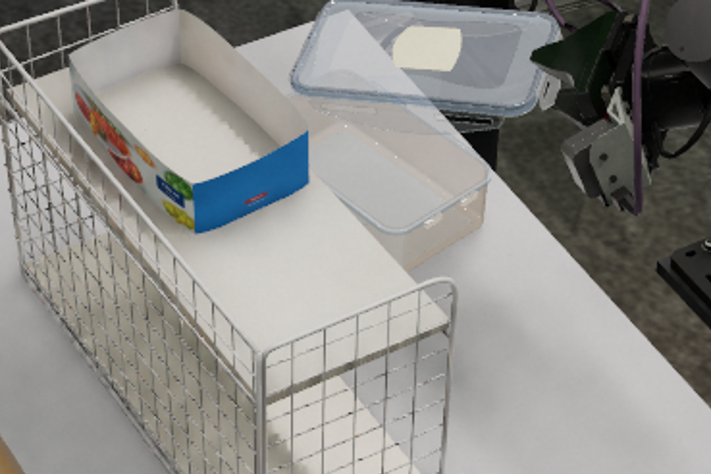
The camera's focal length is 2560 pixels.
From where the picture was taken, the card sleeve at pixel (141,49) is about 2.0 meters away.
